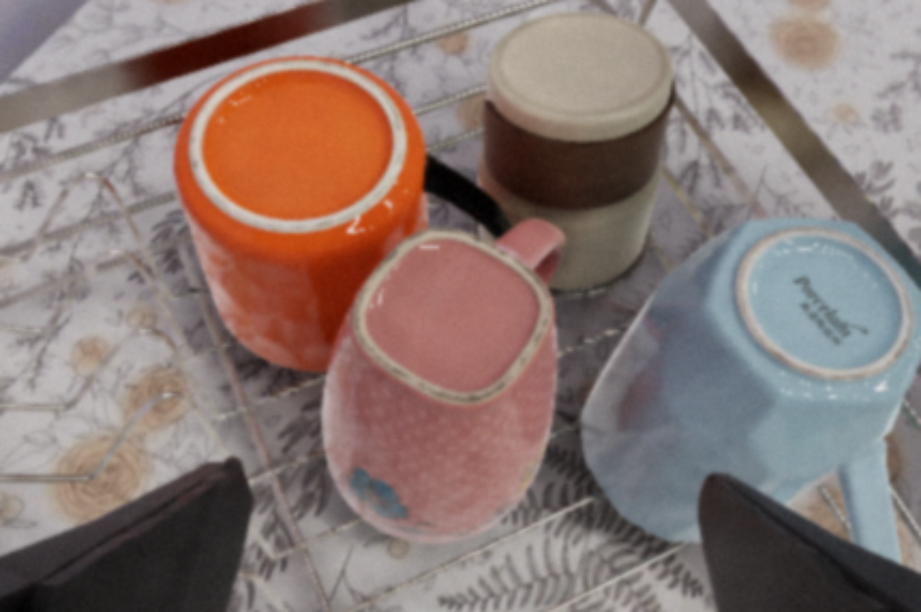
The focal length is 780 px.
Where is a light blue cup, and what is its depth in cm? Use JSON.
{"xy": [829, 326], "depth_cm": 20.4}
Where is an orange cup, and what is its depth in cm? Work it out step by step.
Position in the image: (313, 208)
Edge pixels: (206, 278), (415, 116)
Size in pixels = √((415 − 206)² + (278 − 116)²) = 264 px
True size ≈ 9.1 cm
Depth = focal length × true size ÷ size in pixels = 780 × 9.1 ÷ 264 = 26.9 cm
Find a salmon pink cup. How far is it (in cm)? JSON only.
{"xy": [470, 414], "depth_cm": 20.0}
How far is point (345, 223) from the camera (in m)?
0.240
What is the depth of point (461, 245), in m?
0.218
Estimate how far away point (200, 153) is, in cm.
24.7
